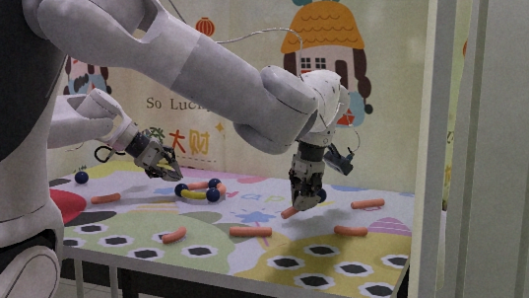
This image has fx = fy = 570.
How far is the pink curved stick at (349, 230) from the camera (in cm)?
115.7
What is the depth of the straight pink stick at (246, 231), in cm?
115.4
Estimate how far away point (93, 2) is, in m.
0.714
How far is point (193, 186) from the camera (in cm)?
143.0
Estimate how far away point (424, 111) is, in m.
0.749
